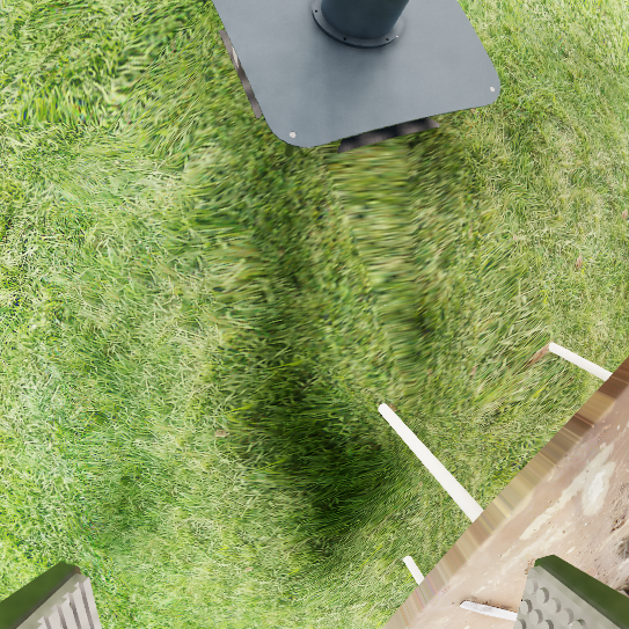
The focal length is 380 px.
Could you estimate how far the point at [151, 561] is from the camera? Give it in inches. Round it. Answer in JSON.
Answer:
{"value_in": 37}
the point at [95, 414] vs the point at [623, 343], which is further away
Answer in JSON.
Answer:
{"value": "point at [623, 343]"}
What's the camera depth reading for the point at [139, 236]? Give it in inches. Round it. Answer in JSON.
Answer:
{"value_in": 34}
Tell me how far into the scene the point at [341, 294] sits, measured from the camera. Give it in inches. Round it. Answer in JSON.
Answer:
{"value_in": 37}
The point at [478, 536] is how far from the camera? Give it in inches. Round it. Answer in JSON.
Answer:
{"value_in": 11}
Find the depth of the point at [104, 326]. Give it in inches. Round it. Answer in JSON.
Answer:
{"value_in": 33}
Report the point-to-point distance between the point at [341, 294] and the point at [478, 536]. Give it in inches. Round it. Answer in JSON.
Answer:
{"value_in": 28}
